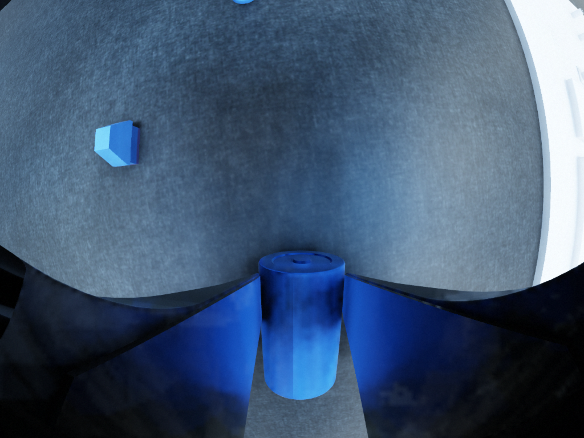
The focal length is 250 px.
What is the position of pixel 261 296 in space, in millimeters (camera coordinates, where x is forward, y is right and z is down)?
(90, -11, 29)

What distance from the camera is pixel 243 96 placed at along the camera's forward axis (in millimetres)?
105

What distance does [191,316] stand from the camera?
0.102 ft

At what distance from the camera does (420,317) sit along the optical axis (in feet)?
0.123

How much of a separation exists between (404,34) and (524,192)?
0.392 ft

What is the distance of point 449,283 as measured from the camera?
11.5cm

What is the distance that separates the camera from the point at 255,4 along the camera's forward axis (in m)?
0.099

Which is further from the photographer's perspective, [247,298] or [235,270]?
[235,270]

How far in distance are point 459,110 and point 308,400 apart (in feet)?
0.605

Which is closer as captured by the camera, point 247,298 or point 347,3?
point 247,298

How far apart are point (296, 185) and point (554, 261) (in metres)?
0.190

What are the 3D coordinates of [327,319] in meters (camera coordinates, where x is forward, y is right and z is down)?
(0.084, 0.013, 0.035)

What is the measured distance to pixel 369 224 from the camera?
11.1 centimetres

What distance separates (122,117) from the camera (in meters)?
0.105

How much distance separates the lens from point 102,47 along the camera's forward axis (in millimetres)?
99

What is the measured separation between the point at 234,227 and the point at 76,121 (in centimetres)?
12.1

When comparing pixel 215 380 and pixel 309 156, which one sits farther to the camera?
pixel 309 156
